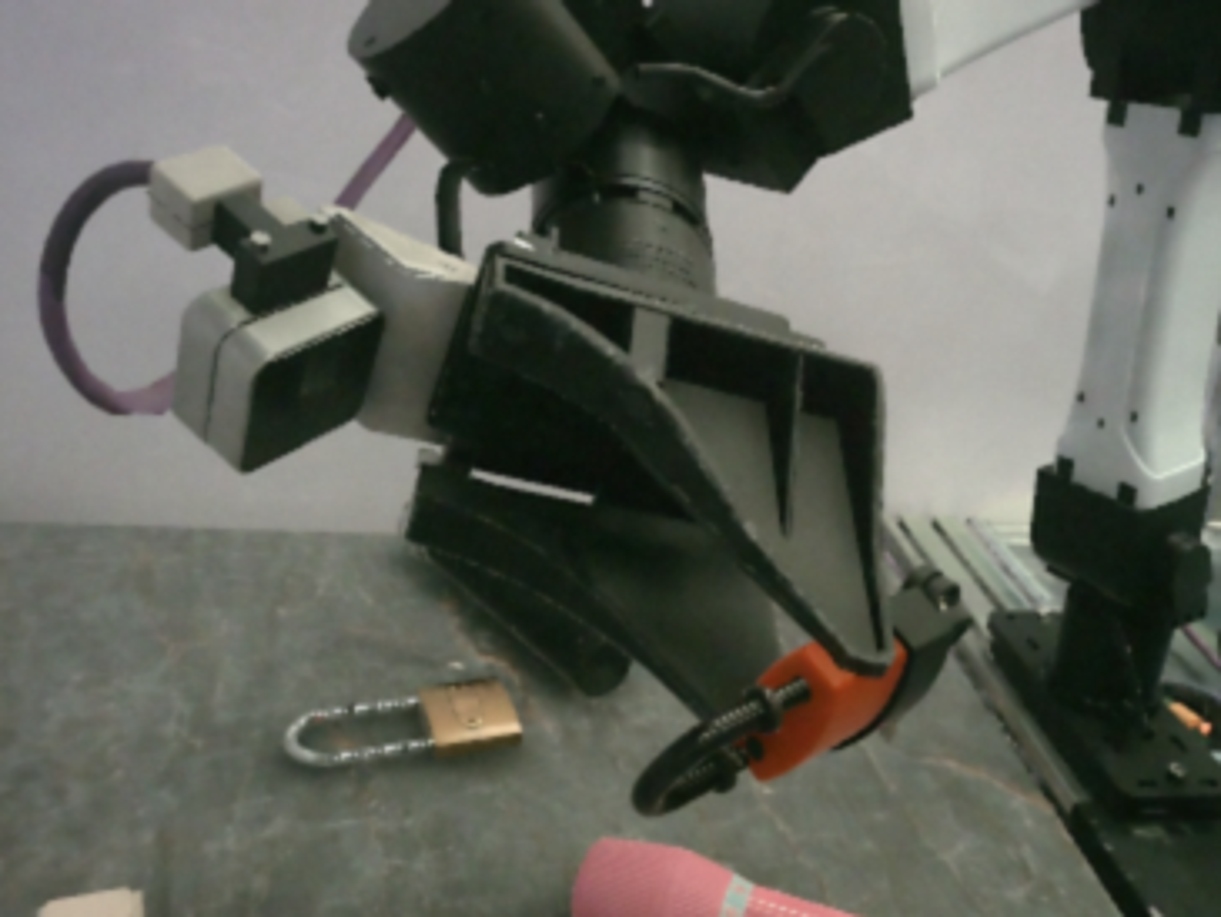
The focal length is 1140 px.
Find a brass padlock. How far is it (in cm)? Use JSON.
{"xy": [476, 717], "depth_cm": 59.7}
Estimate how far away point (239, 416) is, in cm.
26.7
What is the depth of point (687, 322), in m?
0.270
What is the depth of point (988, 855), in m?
0.560
